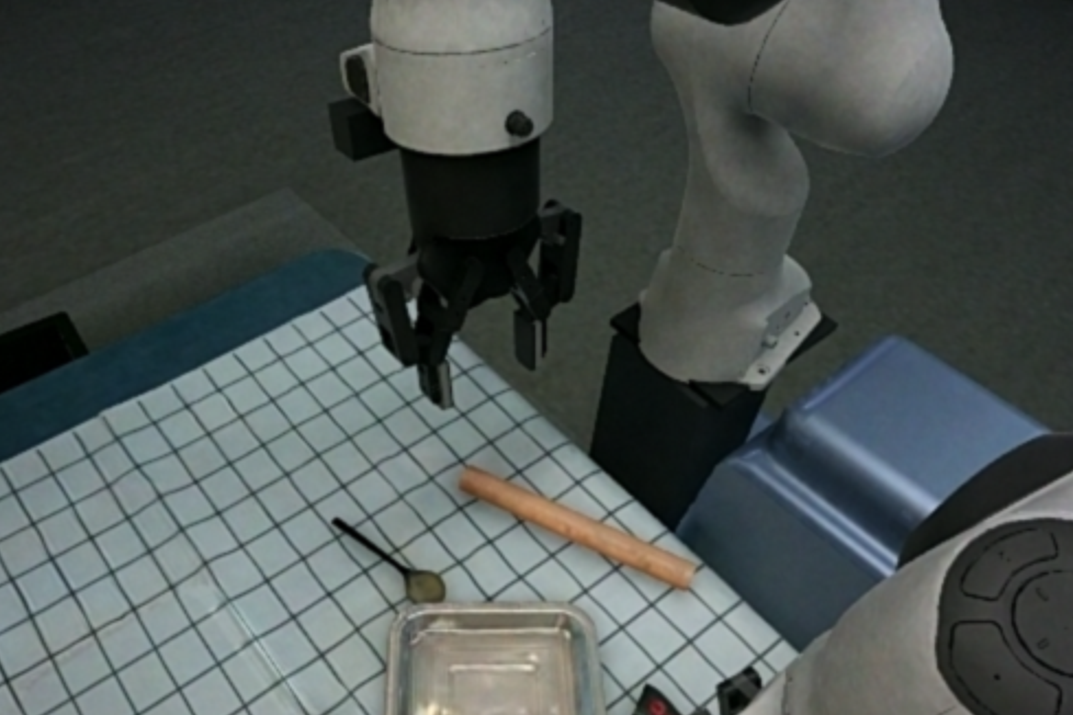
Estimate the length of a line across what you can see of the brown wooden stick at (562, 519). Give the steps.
Physical span ≈ 23.4 cm
Endpoints: (463, 475), (691, 578)
Span in pixels = √((691 − 463)² + (578 − 475)²) = 250 px
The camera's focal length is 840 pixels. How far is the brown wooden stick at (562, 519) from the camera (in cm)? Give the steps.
Distance = focal length × physical span / span in pixels = 840 × 23.4 / 250 = 78.6 cm
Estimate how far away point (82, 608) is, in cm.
75.0
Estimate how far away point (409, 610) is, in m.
0.73
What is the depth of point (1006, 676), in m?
0.25
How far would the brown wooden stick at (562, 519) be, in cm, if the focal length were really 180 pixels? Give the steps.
Distance = focal length × physical span / span in pixels = 180 × 23.4 / 250 = 16.8 cm
